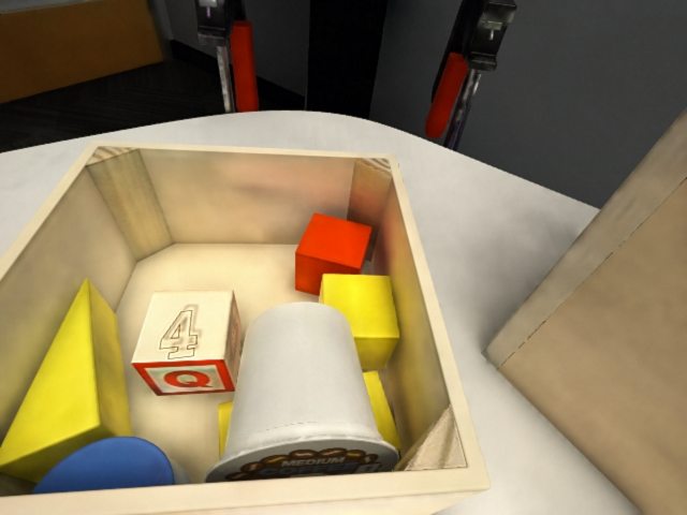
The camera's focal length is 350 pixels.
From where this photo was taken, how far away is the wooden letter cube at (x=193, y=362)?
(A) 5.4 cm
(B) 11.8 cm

(B)

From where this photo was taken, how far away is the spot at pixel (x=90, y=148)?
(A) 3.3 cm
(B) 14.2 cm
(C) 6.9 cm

(B)

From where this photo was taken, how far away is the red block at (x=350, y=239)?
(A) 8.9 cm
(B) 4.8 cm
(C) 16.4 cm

(C)

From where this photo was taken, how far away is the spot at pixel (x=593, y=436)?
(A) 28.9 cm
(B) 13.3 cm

(B)

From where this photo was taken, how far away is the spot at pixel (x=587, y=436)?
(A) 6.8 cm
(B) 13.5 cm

(B)

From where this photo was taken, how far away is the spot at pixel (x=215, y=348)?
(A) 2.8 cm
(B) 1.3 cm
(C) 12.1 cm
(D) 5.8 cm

(C)

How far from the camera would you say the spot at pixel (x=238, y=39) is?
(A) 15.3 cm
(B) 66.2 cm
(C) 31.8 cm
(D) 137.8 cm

(C)

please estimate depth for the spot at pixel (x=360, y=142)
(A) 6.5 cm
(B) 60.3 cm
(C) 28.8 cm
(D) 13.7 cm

(C)

